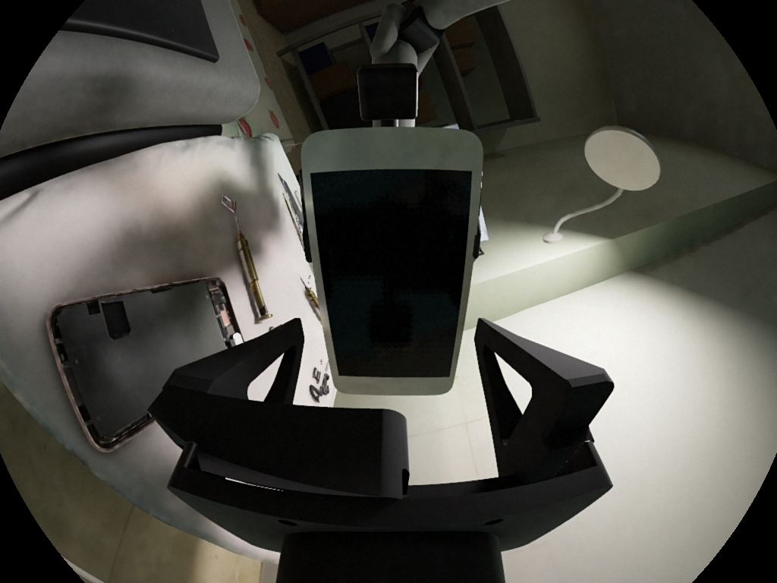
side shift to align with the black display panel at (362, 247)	Left by 13 mm.
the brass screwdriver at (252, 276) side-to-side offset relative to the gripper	Left by 135 mm.
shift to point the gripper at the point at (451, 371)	Right by 39 mm; down by 41 mm.
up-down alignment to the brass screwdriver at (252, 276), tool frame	Down by 31 mm.
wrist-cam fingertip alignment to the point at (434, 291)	Right by 22 mm; up by 16 mm.
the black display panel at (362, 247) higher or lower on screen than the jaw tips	Higher.
